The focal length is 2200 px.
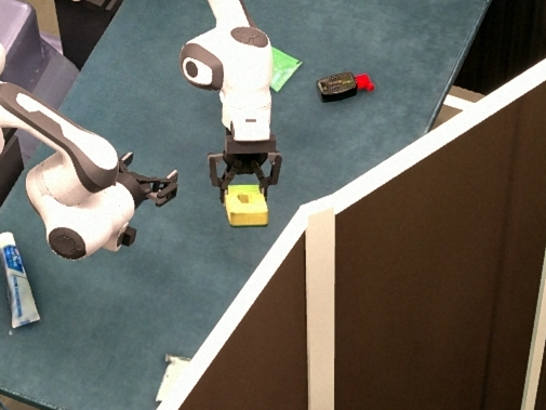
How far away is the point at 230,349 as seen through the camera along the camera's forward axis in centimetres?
304.0

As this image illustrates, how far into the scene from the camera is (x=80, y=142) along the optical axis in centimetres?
375.1

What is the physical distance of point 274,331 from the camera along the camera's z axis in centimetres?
318.3

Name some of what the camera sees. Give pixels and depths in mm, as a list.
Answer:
- block (247, 197): 4101 mm
- black bottle (334, 92): 4401 mm

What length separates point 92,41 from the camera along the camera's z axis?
4.701 meters

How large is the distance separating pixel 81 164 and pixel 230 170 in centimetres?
40.5

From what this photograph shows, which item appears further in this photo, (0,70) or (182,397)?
(0,70)

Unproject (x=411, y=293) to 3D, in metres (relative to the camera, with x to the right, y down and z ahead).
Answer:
(0.218, 0.140, 3.463)

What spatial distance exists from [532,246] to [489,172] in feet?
1.118

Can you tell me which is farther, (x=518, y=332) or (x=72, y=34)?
(x=72, y=34)

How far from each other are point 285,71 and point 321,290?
1280 millimetres

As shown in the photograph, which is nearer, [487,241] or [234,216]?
[487,241]

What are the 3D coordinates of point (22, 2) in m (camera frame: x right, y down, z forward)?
(-0.518, -0.417, 4.548)

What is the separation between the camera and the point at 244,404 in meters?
3.215

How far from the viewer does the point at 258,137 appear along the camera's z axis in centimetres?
396.0

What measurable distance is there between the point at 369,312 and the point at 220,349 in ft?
1.547

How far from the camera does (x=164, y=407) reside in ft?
9.520

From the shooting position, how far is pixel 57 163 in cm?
377.8
